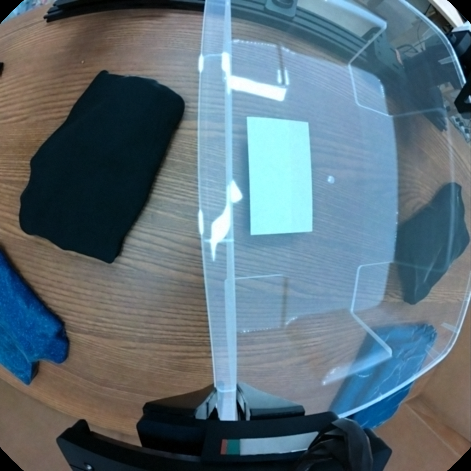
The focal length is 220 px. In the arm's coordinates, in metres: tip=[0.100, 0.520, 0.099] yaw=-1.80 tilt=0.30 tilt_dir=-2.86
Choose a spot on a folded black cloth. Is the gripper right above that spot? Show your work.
Folded black cloth: pixel (118, 111)
Where the gripper would land: (216, 306)
Offset right in the image ≈ -0.099 m
Offset up in the image ≈ 0.219 m
Image right, in the arm's axes = (cos(yaw), sin(yaw)) = (cos(-1.80), sin(-1.80)) = (-0.227, -0.974)
Image up, in the arm's axes = (-sin(yaw), cos(yaw)) = (0.974, -0.227)
Move = offset right × image right + offset up × image up = -0.099 × (-0.227, -0.974) + 0.219 × (0.974, -0.227) = (0.236, 0.047) m
New position = tip + move = (0.100, 0.520) + (0.236, 0.047) = (0.336, 0.567) m
Distance to move = √(0.236² + 0.047²) = 0.241 m
Lined up (within 0.02 m)? 0.241 ≥ 0.02, so no
